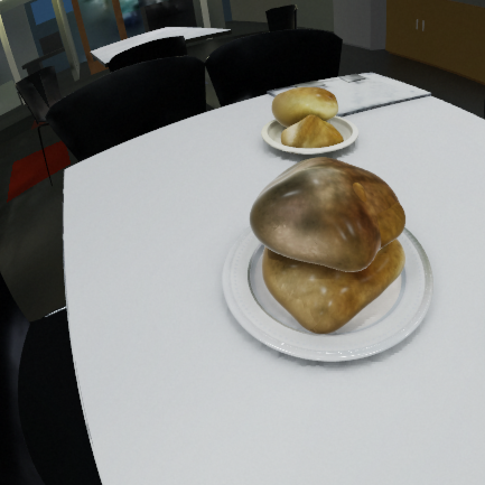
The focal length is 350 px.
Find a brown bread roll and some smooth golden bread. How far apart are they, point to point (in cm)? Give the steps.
Brown bread roll: at (302, 202), depth ≈ 23.7 cm
Smooth golden bread: at (296, 106), depth ≈ 45.7 cm
Difference in the image plane ≈ 18.5 cm
Depth difference = 45.7 − 23.7 = 22.0 cm
Total distance = √(difference in the image plane² + depth difference²) = √(18.5² + 22.0²) = 28.7 cm
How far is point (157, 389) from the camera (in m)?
0.244
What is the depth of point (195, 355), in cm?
26.3
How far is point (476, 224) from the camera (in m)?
0.342
